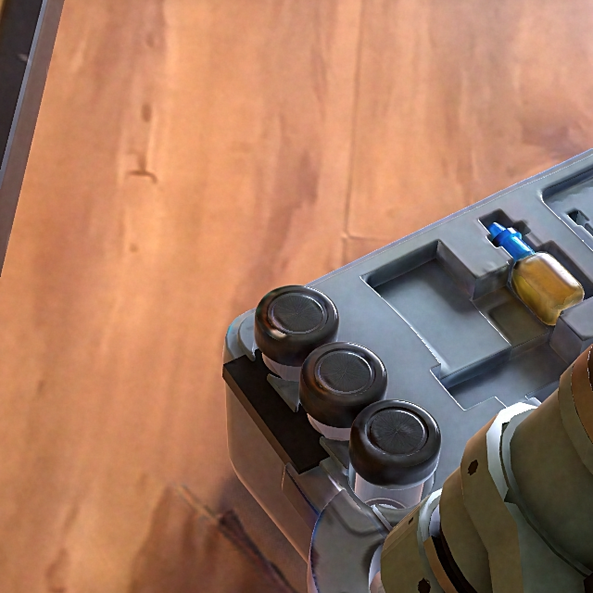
sensor-to-yellow bottle at [535, 277] distance	93.0 centimeters.
distance camera to point [264, 452]	90.6 centimeters.
point [22, 415] camera depth	98.1 centimeters.
camera range to point [237, 139]	111.3 centimeters.
point [33, 317] vs point [372, 0] nearer	Point [33, 317].
